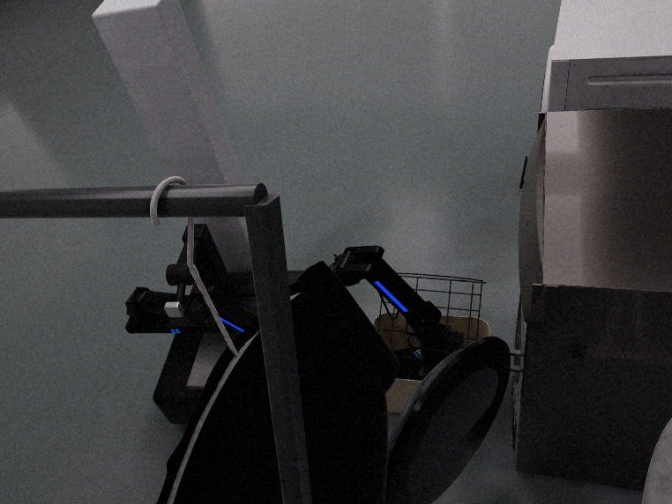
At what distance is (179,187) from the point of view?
0.520m

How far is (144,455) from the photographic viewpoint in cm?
198.7

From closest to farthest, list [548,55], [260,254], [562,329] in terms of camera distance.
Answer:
[260,254], [562,329], [548,55]

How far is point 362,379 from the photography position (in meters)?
0.963

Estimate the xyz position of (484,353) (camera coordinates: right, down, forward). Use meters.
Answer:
(0.328, 0.226, 1.325)

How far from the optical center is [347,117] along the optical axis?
326.3cm

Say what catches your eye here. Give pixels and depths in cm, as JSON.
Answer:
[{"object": "dryer door", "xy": [428, 433], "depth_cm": 126.4}, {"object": "grey clothes rack", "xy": [273, 298], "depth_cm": 52.6}, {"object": "coat hanger", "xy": [190, 242], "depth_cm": 56.6}]

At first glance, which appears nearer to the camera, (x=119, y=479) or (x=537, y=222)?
(x=537, y=222)

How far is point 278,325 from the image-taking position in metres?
0.538

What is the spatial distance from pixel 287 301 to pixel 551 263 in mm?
801

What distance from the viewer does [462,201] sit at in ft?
8.599

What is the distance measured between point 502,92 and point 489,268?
4.105ft

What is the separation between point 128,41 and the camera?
4.616 ft

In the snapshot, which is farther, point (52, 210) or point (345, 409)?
point (345, 409)

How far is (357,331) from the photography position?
3.070 feet

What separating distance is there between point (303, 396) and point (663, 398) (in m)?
0.915

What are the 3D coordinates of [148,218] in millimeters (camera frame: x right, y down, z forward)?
(-941, -166, 2938)

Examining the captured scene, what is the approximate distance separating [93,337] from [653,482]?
2.118 meters
